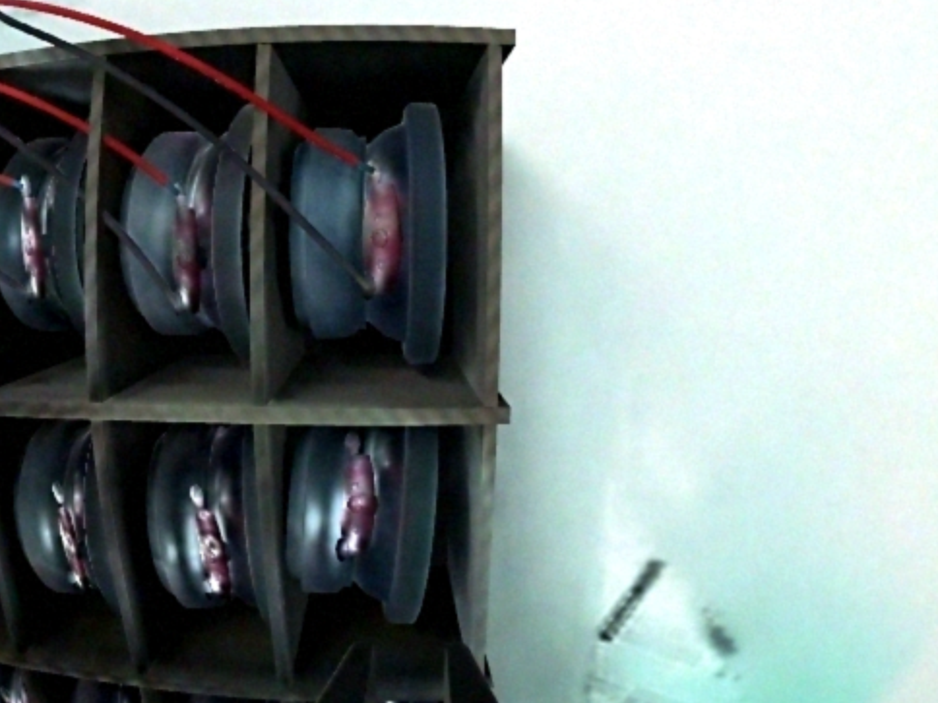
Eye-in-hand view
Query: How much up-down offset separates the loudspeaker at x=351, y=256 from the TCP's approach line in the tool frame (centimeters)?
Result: up by 5.7 cm
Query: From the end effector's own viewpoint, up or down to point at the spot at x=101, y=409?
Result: up
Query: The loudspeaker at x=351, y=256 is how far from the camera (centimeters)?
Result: roughly 11.6 cm
